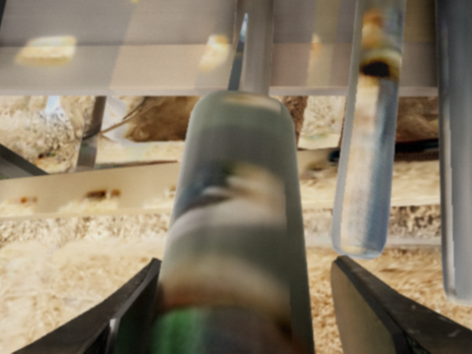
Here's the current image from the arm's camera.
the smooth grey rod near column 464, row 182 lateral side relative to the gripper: right
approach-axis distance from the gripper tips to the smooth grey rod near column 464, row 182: 0.127 m
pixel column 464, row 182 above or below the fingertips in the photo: above
